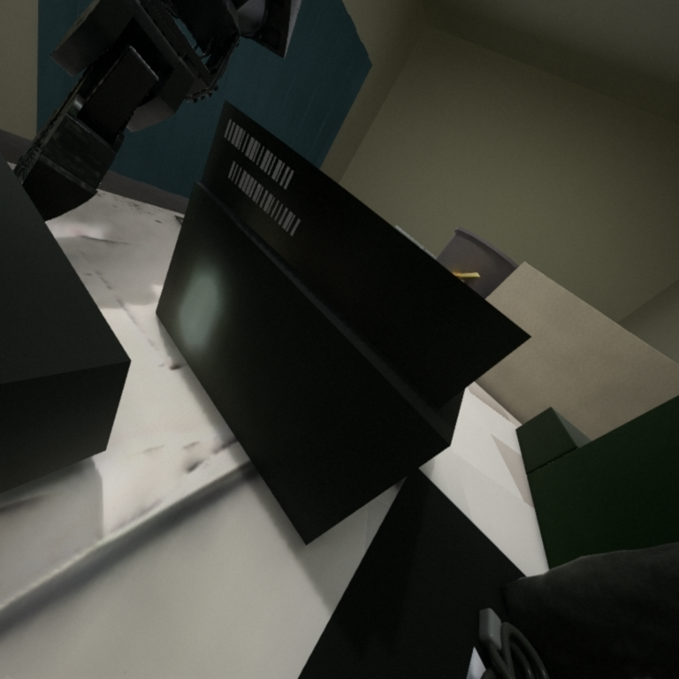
<question>depth of the black box near [231, 324]
(in inches) Roughly is fine.</question>
<answer>About 7 in from the camera.</answer>
<question>How far from the black box near [231, 324] is the dark green box near [537, 432] in inches? Roughly is fine.</question>
<answer>approx 26 in</answer>
<question>Which one is farther, camera-wise: the coiled cable near [504, 641] or the dark green box near [537, 432]?</question>
<answer>The dark green box is further away.</answer>
<question>Along the viewing direction, how far away is the surface at [591, 593] in inches? Roughly is fine.</question>
<answer>About 7 in.</answer>
<question>What's the range from the camera to the surface at [618, 483] in inches? Roughly is fine.</question>
<answer>Somewhere near 12 in.</answer>
<question>Work out how far the surface at [85, 410] is from the camera's viewpoint. (in inches) Roughly is fine.</question>
<answer>Approximately 4 in.</answer>
